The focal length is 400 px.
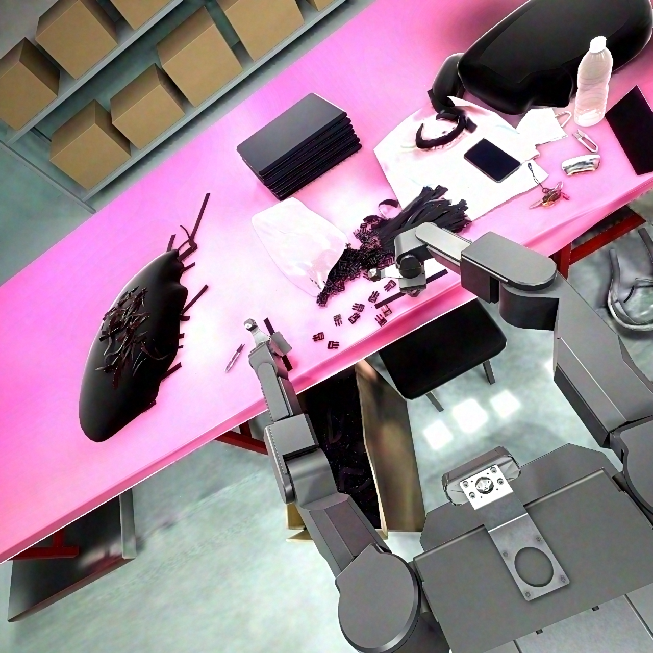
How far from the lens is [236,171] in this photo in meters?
1.718

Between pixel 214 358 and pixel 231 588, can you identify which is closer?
pixel 214 358

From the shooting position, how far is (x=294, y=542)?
1677 millimetres

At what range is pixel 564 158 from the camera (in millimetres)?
1070

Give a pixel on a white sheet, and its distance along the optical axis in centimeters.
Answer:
(485,196), 112.3 centimeters

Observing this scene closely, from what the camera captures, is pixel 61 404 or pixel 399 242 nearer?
pixel 399 242

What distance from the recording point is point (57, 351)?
1.720 meters

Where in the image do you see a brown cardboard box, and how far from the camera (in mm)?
[374, 391], 1321 mm

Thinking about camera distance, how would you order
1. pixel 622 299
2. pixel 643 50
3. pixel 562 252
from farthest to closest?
pixel 622 299 > pixel 562 252 > pixel 643 50

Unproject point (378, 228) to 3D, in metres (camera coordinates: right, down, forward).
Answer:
(0.161, -0.300, 1.235)

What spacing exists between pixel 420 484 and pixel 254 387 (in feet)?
2.664

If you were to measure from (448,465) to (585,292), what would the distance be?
0.876 m

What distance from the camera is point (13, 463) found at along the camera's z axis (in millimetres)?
1529

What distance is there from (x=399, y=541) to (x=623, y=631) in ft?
3.643

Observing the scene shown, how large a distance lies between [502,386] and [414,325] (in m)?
0.710

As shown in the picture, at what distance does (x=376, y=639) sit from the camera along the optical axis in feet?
1.601

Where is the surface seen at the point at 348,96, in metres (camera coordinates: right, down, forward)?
(0.086, -0.914, 1.601)

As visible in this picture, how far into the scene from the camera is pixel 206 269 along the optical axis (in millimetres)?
1524

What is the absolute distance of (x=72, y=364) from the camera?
64.34 inches
